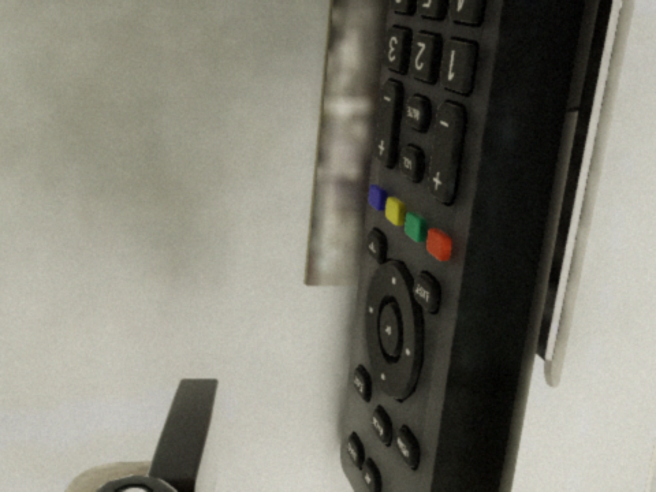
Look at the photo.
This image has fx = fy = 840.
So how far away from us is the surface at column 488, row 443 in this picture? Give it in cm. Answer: 15.5 centimeters
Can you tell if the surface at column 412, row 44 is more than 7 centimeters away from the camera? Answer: yep
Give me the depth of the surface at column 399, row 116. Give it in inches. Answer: 6.5 inches
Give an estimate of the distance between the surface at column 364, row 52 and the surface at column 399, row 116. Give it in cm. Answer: 2.0 centimeters
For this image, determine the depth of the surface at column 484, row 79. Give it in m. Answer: 0.134 meters
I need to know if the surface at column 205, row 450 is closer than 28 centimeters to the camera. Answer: yep
